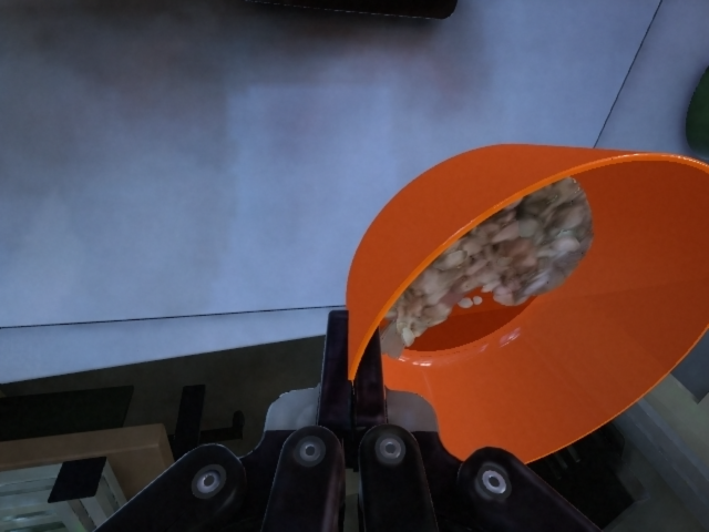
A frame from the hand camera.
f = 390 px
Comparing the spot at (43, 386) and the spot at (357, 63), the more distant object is the spot at (43, 386).
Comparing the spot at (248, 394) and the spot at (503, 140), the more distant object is the spot at (248, 394).
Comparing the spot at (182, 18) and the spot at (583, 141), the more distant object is the spot at (583, 141).
